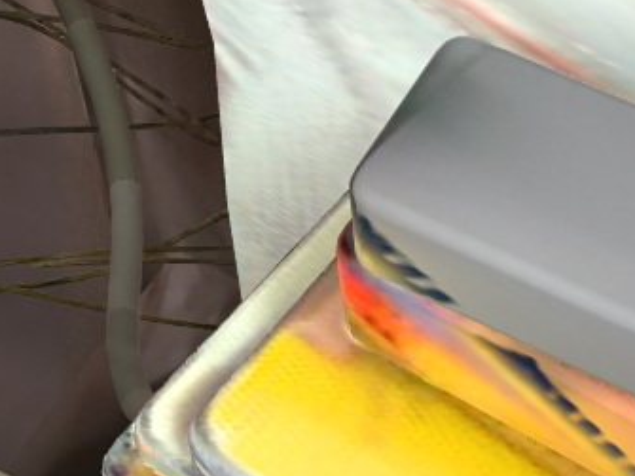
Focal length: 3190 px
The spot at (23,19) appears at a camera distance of 914 millimeters.
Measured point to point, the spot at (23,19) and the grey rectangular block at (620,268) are 559 millimeters apart.
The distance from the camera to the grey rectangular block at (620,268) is 372 millimeters.
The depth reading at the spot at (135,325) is 596 millimeters.
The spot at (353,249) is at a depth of 400 millimeters.
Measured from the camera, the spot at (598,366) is 375 millimeters away.
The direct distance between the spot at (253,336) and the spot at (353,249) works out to 29 millimeters.
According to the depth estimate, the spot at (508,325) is 381 millimeters from the camera.
